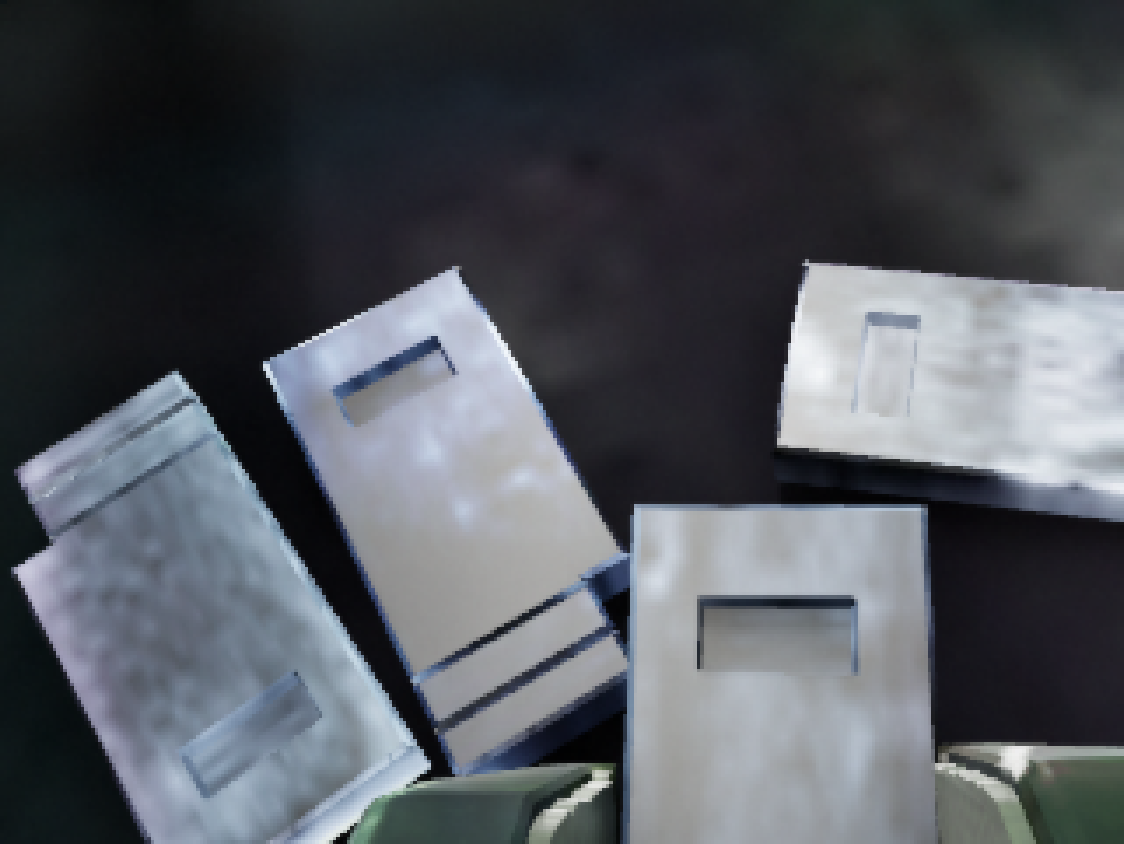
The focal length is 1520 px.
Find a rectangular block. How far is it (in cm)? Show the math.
Position in the image: (859, 418)
Edge pixels: (1033, 511), (1059, 287)
Size in pixels = √((1059 - 1033)² + (511 - 287)²) = 226 px
True size ≈ 1.9 cm
Depth = focal length · true size / size in pixels = 1520 · 1.9 / 226 = 12.8 cm
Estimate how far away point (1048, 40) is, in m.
0.155
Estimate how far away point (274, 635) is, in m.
0.117
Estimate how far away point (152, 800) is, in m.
0.111
